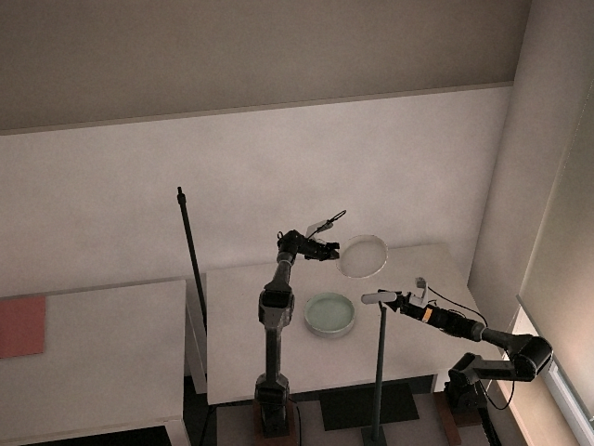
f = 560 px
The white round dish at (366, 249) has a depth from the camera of 6.4 ft.
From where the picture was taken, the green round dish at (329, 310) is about 6.7 ft away.
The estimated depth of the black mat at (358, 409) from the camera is 5.9 ft.
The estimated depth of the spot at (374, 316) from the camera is 6.7 ft.
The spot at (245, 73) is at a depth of 5.7 ft.
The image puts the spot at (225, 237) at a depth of 7.1 ft.
